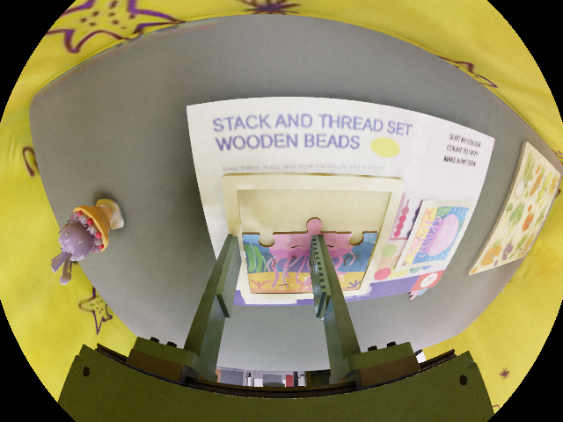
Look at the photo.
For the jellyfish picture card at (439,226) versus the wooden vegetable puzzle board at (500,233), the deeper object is the wooden vegetable puzzle board.
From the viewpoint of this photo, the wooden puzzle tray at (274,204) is 117mm away.
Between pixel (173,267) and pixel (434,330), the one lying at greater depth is pixel (434,330).
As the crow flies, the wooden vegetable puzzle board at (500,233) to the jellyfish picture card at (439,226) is 211mm.
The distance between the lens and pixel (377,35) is 93mm.
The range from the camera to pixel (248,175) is 106mm.
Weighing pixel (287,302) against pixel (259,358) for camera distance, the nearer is pixel (287,302).
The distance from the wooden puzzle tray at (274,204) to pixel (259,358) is 379mm.
